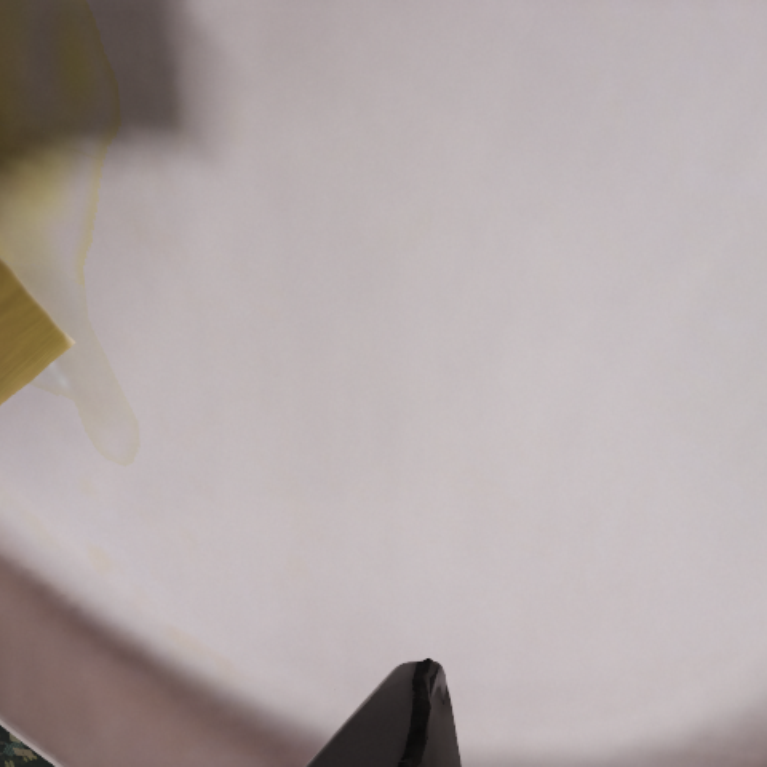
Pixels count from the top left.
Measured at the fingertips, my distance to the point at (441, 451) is 7.6cm.
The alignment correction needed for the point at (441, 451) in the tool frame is 2.6cm left and 2.1cm down.
